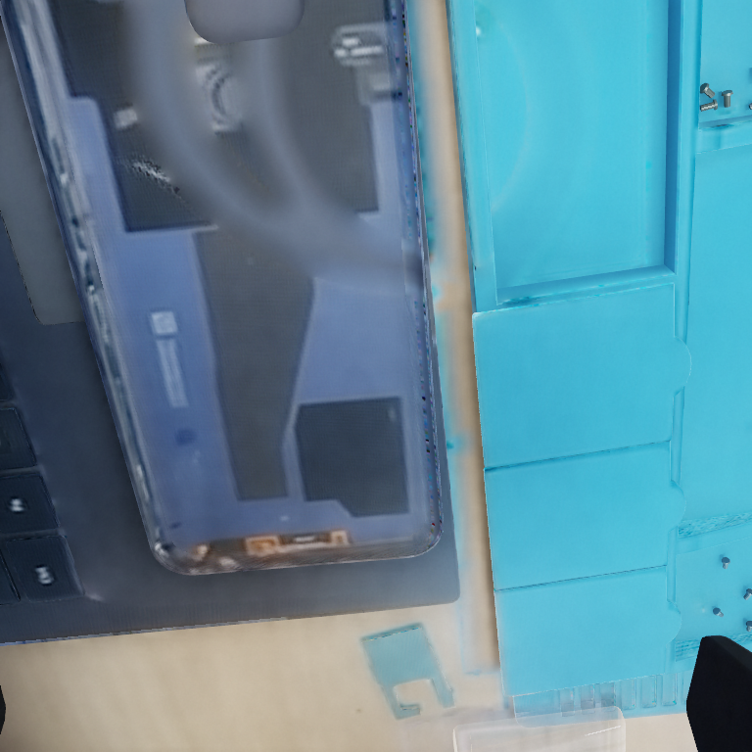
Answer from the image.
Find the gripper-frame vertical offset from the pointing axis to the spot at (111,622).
Go 7.2cm down.
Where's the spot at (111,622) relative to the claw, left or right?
Left, no doubt.
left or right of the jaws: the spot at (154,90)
Left, no doubt.
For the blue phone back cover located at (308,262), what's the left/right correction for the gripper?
1.0cm left, roughly.
